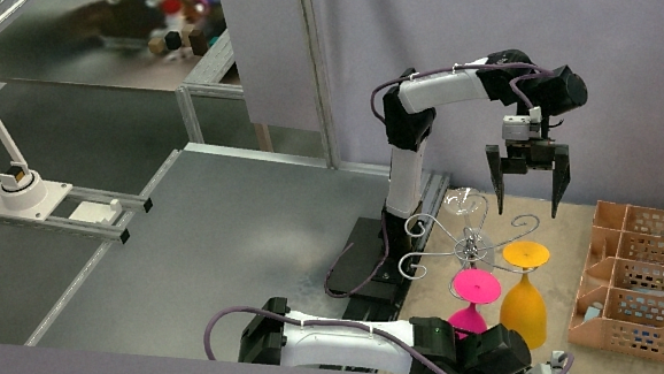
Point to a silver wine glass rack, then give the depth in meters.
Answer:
(472, 247), 1.444 meters

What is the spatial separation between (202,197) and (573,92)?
107.4cm

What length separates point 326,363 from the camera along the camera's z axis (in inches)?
47.40

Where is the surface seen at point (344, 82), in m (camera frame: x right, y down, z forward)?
(0.029, -0.250, 2.063)

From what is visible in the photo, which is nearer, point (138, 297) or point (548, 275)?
point (548, 275)

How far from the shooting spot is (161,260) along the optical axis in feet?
6.60

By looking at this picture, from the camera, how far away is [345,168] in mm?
2171

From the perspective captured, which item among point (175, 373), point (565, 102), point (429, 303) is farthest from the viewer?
point (429, 303)

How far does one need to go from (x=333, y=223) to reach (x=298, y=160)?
0.880ft

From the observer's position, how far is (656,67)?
172.0 centimetres

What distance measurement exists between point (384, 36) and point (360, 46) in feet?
0.23

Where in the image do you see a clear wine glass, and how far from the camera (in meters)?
(462, 205), 1.519 meters

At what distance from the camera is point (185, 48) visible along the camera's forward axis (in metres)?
2.97

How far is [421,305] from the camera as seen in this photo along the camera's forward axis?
1801 mm

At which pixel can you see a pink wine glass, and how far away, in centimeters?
(477, 284), 137.2 centimeters

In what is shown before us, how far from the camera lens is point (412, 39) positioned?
1.92 metres

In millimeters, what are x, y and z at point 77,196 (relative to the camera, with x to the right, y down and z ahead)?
(-637, 23, 2202)

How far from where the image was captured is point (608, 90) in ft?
5.89

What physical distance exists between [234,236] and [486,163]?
0.62 m

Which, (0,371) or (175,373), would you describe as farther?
(0,371)

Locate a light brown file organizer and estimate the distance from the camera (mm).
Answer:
(603, 266), 1726 mm
